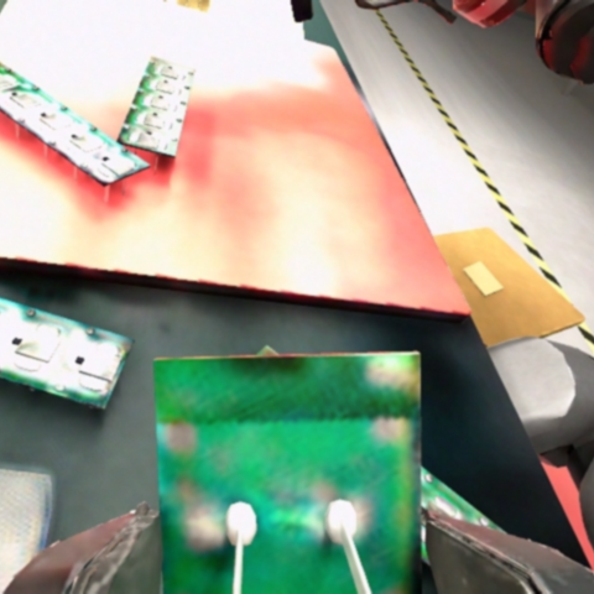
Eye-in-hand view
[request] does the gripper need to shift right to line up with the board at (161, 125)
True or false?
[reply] False
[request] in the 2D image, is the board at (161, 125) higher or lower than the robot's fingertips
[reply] Higher
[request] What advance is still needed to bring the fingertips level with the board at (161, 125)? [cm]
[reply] 31.3 cm
